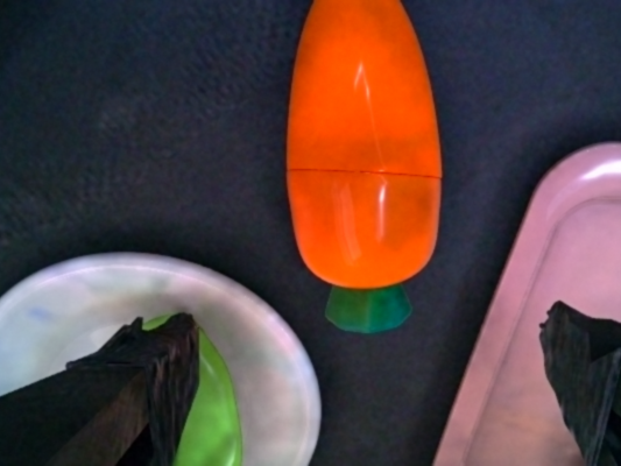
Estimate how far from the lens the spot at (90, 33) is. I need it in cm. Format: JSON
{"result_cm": 18.8}
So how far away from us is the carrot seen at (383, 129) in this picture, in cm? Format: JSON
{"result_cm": 16.5}
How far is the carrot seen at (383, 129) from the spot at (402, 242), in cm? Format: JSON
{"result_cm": 2.6}
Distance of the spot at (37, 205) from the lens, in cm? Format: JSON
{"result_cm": 20.8}
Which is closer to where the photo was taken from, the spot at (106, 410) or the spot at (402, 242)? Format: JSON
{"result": "spot at (106, 410)"}
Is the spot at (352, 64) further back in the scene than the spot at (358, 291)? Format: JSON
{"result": false}
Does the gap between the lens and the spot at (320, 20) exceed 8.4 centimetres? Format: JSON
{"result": true}
